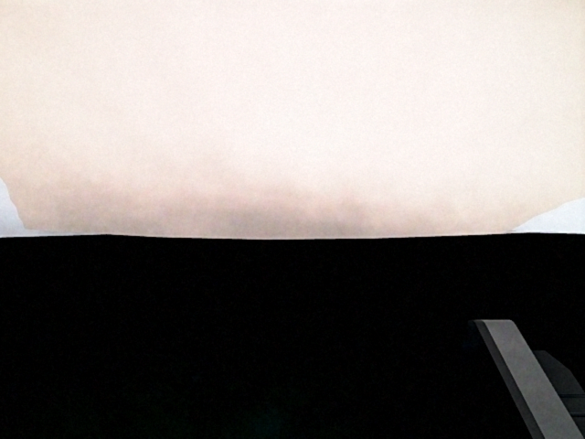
The point at (73, 426) sits 140 millimetres from the camera.
Measured from the camera, the farther of the point at (329, 122) and the point at (498, 301) is the point at (498, 301).
Along the camera's viewing axis, the point at (179, 61) is 93 millimetres out.
Depth-wise, the point at (22, 270) exceeds the point at (401, 131) by 22 millimetres.
The real-world distance between the point at (370, 268) and the point at (179, 61) is approximately 57 millimetres.
Taking depth into account, the point at (73, 426) and the point at (329, 122) are 99 millimetres apart.
The point at (370, 268) sits 121 millimetres from the camera.
